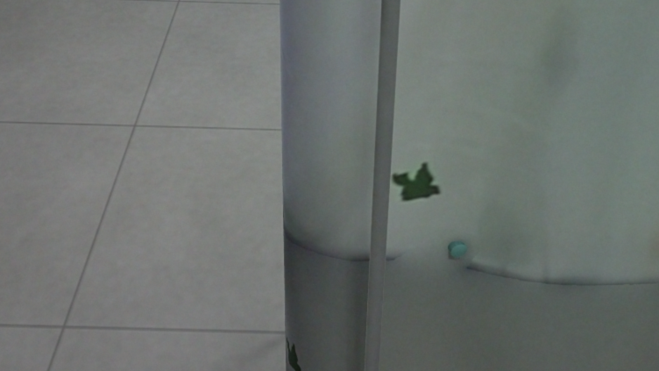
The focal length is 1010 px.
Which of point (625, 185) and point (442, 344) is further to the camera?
point (442, 344)

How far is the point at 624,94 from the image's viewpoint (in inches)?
36.16

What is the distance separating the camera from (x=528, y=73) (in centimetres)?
91.1

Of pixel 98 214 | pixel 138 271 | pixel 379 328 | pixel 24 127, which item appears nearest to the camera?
pixel 379 328

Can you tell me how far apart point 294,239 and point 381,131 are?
23.2 centimetres

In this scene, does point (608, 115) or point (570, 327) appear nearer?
point (608, 115)

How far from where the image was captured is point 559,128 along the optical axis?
0.941 m

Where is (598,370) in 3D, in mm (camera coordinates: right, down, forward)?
(305, 209, 1132)

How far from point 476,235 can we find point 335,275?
15.7 centimetres

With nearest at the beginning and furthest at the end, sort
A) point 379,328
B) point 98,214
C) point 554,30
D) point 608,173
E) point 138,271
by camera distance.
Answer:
point 554,30 < point 608,173 < point 379,328 < point 138,271 < point 98,214

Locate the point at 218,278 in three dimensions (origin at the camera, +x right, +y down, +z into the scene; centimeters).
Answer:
(-23.5, 19.7, 214.1)

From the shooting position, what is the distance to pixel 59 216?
230.9cm

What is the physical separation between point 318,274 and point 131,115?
1690 millimetres

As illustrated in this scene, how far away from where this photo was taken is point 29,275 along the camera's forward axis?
7.025ft

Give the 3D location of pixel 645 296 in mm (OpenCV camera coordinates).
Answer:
(338, 118, 1068)

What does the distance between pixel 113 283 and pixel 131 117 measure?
659 mm

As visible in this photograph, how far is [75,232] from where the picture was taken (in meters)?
2.261

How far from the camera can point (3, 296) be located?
2.089 metres

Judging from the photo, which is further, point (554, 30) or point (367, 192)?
point (367, 192)

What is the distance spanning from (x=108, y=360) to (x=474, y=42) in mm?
1266

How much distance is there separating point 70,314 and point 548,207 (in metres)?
1.306

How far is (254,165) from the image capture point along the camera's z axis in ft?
8.153

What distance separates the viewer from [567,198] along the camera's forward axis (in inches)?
38.92
